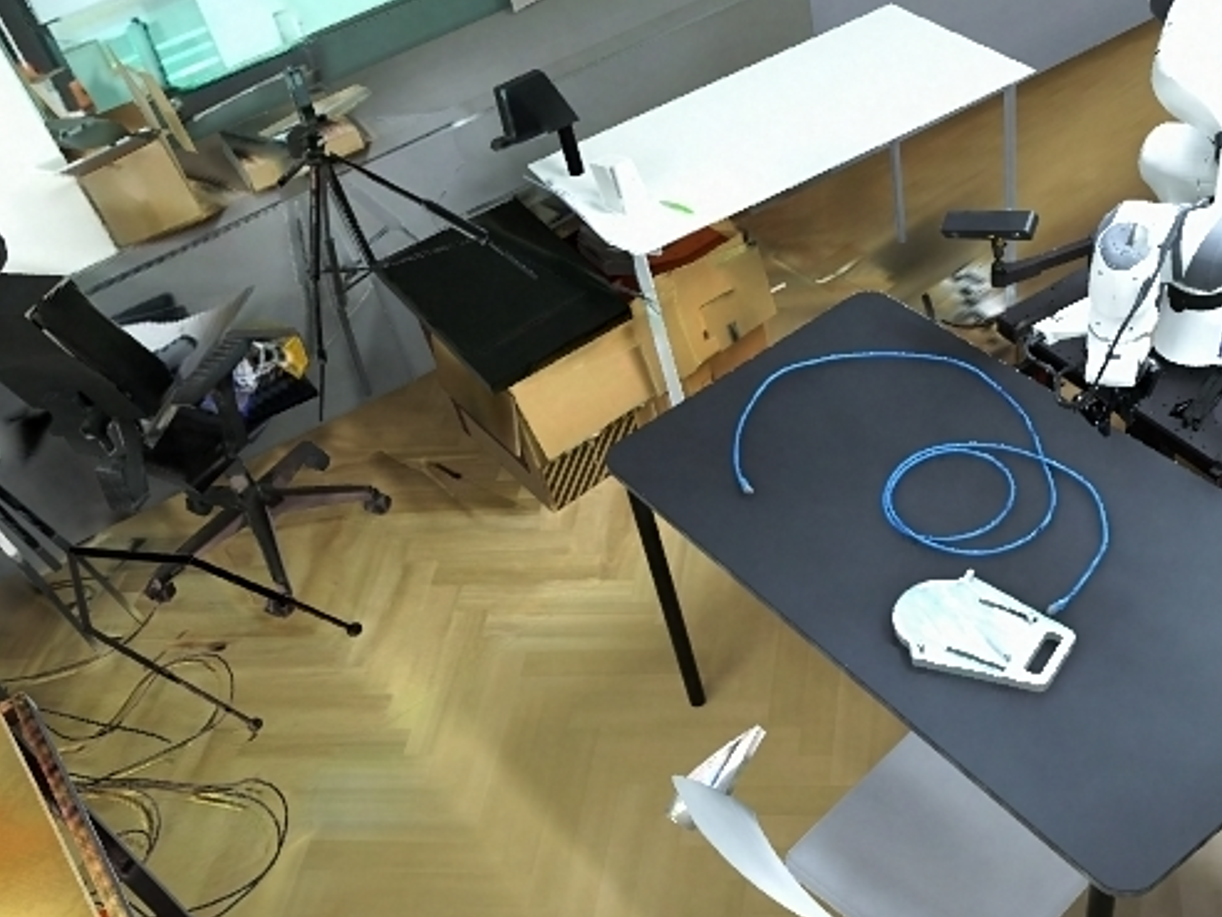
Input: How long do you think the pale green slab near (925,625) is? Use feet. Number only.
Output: 0.9
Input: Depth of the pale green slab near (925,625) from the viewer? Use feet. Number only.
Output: 6.9
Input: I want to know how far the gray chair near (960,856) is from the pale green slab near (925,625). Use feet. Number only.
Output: 1.3
